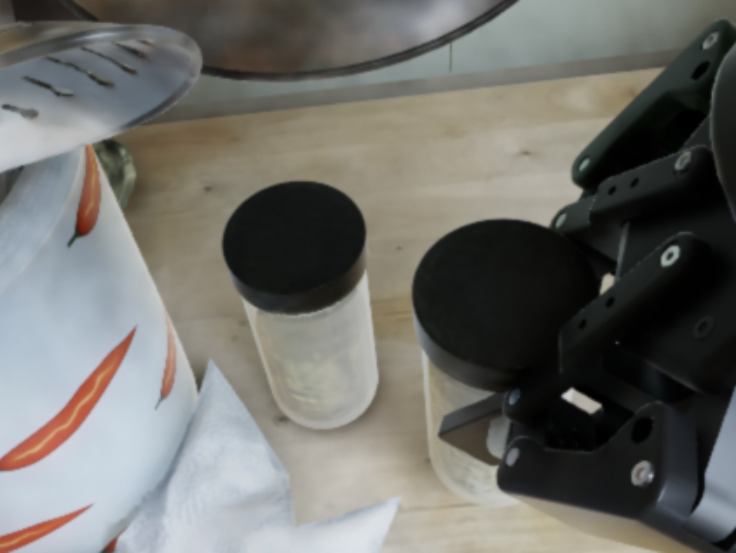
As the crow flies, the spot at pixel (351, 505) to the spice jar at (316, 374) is 60 millimeters.
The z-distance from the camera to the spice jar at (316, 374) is 321 millimeters.
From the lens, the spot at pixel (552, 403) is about 218 millimeters away.
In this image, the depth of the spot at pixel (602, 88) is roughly 469 millimeters.
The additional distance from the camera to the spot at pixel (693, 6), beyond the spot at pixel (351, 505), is 120 millimeters.
